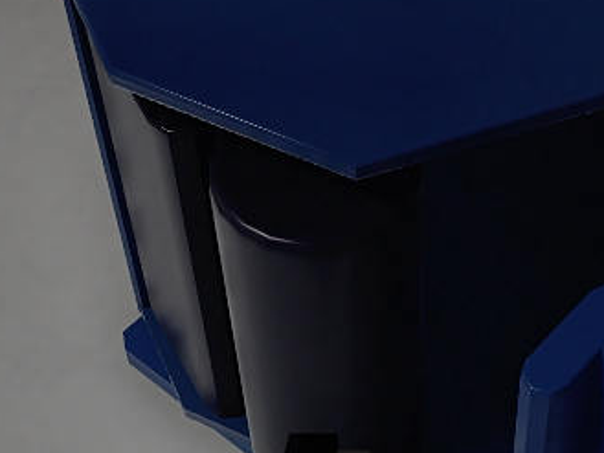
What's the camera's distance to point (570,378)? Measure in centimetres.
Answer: about 13.2 cm
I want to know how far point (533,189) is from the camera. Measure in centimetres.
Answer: about 19.7 cm
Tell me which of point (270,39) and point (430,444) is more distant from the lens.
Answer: point (430,444)
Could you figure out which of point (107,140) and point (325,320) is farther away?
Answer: point (107,140)
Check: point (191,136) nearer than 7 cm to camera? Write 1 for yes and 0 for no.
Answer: 0
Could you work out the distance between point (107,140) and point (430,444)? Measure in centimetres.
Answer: about 4.8 cm
